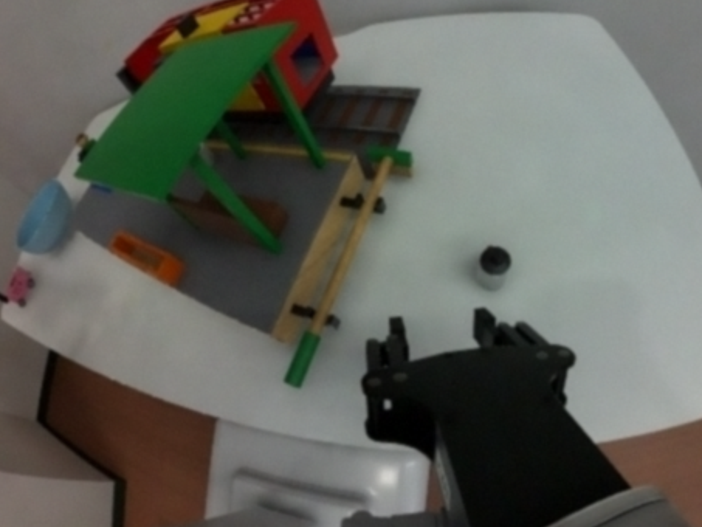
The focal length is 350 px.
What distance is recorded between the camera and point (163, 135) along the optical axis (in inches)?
6.73

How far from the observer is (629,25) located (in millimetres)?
359

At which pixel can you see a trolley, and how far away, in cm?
(16, 292), 43.9 cm

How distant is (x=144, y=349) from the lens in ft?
1.090

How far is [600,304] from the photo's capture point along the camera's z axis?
226 mm

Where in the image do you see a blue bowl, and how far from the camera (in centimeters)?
[33,231], 47.8 centimeters

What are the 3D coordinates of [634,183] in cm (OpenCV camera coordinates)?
(28.0, -7.2, 25.3)

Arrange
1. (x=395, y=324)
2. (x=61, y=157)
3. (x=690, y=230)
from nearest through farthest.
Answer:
(x=395, y=324) → (x=690, y=230) → (x=61, y=157)

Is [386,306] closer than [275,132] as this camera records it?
Yes

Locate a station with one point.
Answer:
(261,107)

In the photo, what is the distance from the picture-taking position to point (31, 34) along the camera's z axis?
0.448 meters

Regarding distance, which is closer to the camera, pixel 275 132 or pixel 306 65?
pixel 306 65

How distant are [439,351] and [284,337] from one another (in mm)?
123

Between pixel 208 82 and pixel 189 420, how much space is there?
1222 millimetres

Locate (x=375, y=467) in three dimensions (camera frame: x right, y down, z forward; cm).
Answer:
(4.5, 39.7, 59.1)

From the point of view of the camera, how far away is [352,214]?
0.329 m

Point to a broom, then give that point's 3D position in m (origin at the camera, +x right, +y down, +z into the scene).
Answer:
(299, 365), at (-0.037, 0.073, 0.239)

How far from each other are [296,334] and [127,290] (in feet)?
0.836

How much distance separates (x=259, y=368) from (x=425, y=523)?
0.242 m

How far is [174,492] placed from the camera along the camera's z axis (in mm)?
960

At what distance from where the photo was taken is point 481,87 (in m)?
0.357
